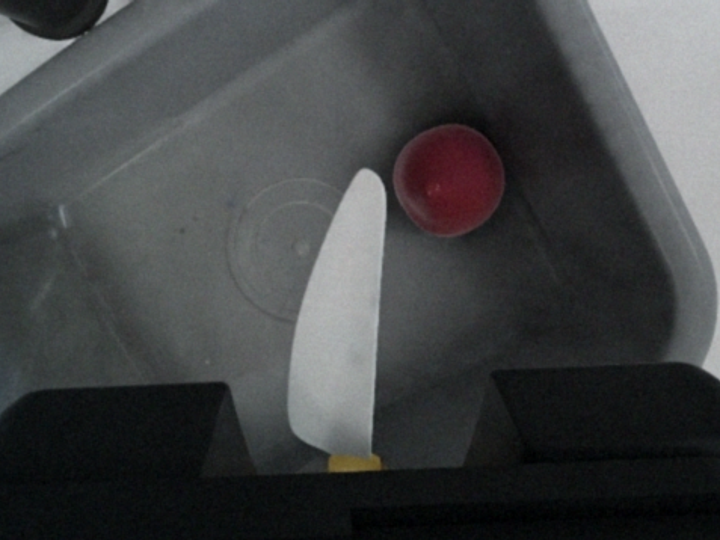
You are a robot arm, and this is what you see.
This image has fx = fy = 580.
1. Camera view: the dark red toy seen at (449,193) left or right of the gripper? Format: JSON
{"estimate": "right"}
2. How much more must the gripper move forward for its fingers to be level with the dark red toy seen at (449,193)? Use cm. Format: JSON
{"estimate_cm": 7.0}
